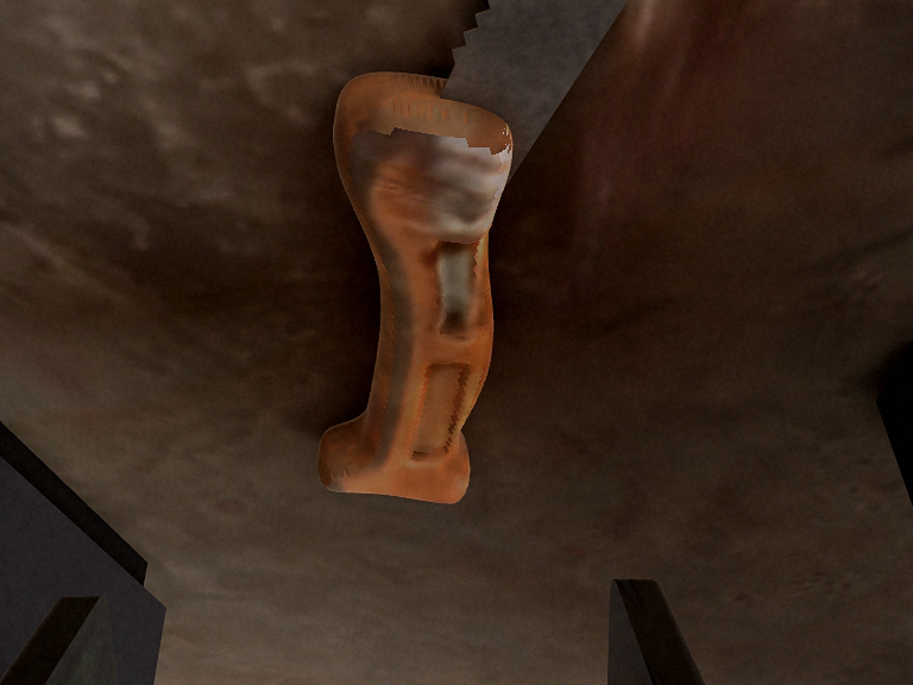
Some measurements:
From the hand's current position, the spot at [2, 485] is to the left.
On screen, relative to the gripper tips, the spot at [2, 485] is higher.
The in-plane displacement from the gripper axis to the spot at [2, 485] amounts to 12.0 cm left and 4.1 cm down.
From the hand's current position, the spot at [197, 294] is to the left.
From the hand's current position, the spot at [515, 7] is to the right.
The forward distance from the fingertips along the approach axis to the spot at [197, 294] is 15.0 cm.
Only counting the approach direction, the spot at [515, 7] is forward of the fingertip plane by 8.7 cm.
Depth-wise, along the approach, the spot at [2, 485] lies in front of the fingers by 16.3 cm.
